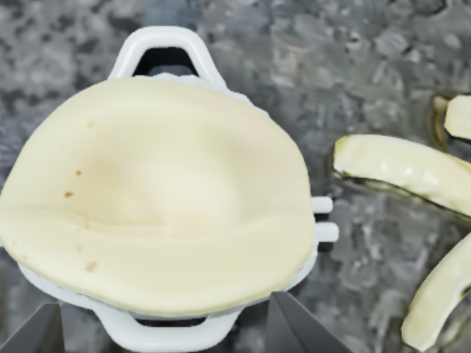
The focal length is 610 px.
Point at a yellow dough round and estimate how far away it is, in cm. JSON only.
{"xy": [233, 198], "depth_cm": 16.5}
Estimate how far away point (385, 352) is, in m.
0.166
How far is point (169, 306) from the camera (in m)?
0.110
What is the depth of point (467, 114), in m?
0.172
